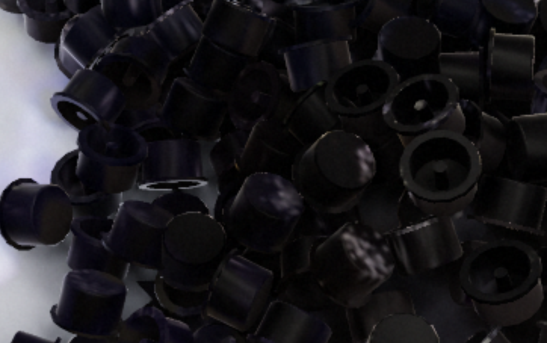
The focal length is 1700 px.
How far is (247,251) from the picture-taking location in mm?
460

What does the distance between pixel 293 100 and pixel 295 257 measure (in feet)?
0.19

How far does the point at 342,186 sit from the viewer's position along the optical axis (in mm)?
433

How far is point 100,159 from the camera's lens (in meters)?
0.47

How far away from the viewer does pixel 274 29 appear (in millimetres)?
498

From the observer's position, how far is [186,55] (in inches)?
20.09

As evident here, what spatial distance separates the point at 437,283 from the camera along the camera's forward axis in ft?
1.46

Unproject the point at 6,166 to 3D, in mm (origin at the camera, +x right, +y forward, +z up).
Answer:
(-79, 501, 1)

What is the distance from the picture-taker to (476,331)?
1.448 feet

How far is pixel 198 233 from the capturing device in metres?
0.46

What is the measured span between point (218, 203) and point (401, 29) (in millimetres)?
71

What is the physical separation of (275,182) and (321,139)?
0.066 ft

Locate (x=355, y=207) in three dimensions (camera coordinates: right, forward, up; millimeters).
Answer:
(22, 452, -10)

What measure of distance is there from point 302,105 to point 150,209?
51 millimetres

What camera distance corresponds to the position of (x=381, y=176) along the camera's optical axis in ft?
1.49

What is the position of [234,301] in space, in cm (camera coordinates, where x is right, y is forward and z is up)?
(-1.0, 43.6, -3.3)
